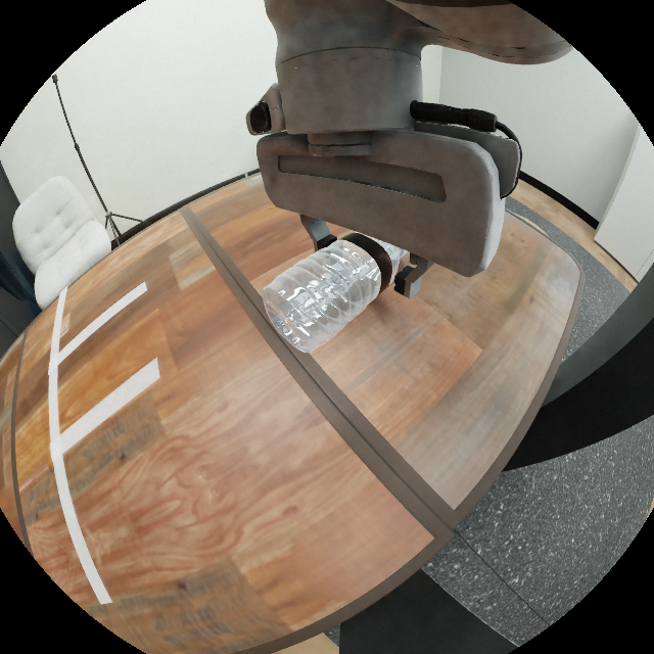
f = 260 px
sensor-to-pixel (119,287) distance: 28.7 cm.
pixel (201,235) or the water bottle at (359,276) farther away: Pixel (201,235).
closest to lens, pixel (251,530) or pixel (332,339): Pixel (251,530).
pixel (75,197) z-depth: 89.1 cm.
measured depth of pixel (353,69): 7.6 cm.
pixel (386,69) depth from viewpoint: 7.6 cm.
